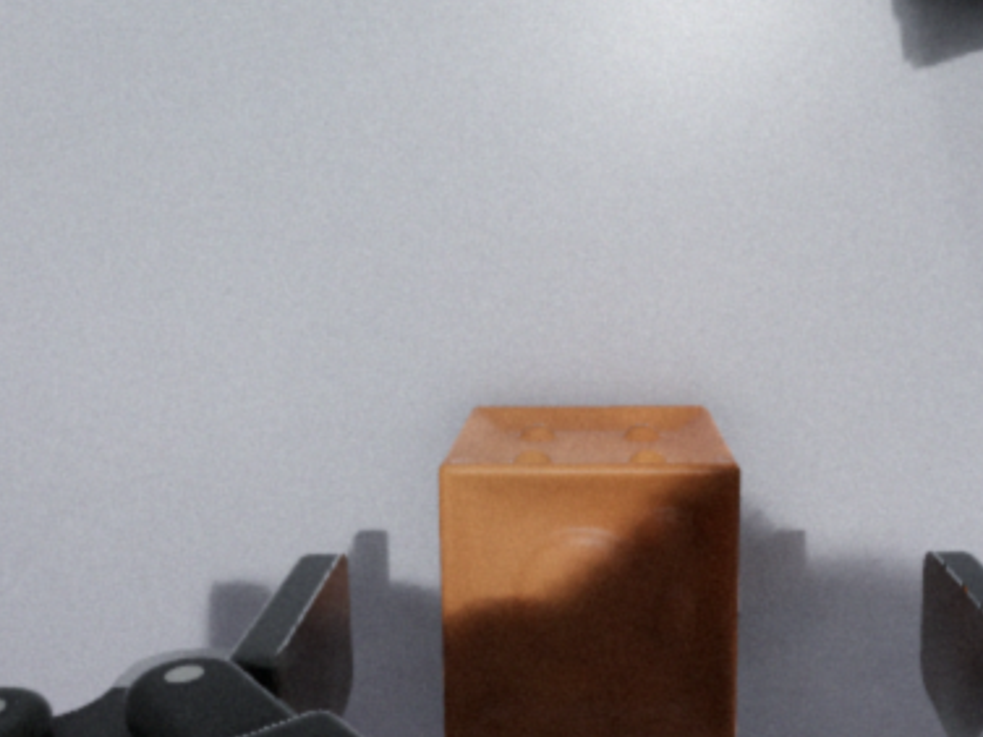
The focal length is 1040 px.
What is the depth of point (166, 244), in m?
0.23
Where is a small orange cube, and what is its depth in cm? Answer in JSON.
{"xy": [539, 589], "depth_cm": 18.8}
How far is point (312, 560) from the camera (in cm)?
14.7
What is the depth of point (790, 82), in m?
0.23
